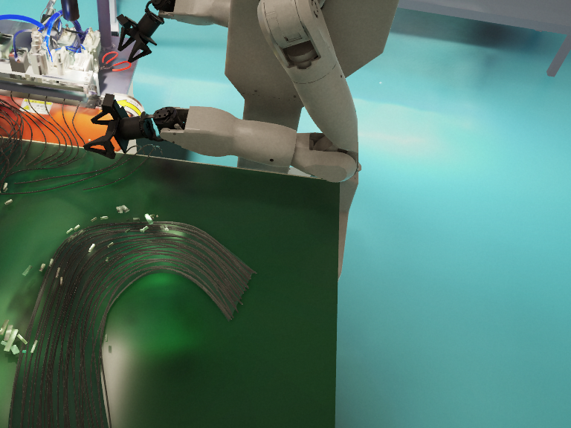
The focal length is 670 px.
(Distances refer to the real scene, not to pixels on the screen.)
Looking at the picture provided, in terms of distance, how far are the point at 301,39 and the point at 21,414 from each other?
0.954 metres

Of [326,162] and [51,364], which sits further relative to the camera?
[326,162]

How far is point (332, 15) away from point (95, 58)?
0.843 m

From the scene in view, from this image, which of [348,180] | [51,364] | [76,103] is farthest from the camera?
[348,180]

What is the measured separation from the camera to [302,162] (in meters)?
1.669

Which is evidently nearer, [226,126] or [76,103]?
[226,126]

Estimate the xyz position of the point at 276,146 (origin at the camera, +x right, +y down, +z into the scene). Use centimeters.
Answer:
(-2.1, -16.8, 164.8)

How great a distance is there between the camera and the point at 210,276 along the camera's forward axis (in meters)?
1.589

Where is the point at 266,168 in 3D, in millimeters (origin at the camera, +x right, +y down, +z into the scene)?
(-57, -137, 1992)

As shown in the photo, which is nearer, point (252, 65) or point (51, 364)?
point (51, 364)

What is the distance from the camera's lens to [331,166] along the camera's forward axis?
1.664 m

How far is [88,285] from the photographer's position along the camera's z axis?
4.990 ft

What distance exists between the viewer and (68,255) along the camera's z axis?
156.9cm

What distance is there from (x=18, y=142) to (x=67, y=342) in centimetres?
62.0

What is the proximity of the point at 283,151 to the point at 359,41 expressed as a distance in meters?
0.323

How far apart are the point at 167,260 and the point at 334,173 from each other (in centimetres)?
46.5

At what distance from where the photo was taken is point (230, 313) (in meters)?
1.548

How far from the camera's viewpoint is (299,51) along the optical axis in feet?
4.799

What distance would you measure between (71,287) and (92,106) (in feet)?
2.029

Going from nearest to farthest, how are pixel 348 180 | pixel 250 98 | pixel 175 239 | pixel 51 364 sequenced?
pixel 51 364 → pixel 175 239 → pixel 250 98 → pixel 348 180

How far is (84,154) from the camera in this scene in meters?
1.761

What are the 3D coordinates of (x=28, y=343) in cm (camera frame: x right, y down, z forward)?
(-54.8, 27.7, 142.3)

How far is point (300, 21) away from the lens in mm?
1369
